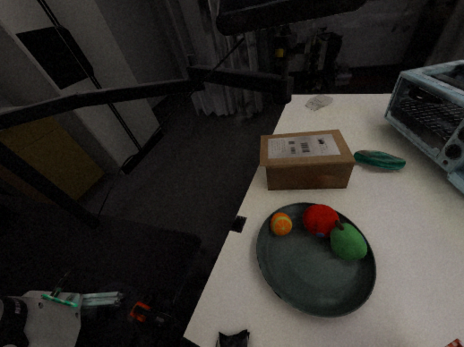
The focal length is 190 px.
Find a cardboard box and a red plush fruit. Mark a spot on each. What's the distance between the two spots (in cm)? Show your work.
Cardboard box: at (315, 172), depth: about 52.9 cm
Red plush fruit: at (318, 225), depth: about 42.7 cm
Difference across the image: about 12.6 cm
Depth difference = 52.9 - 42.7 = 10.2 cm
Straight-line distance = sqrt(difference across the image^2 + depth difference^2) = sqrt(12.6^2 + 10.2^2) = 16.2 cm
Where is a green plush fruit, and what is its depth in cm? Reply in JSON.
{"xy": [342, 237], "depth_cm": 39.2}
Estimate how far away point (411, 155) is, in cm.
61.4
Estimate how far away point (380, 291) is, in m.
0.38
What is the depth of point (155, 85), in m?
0.41
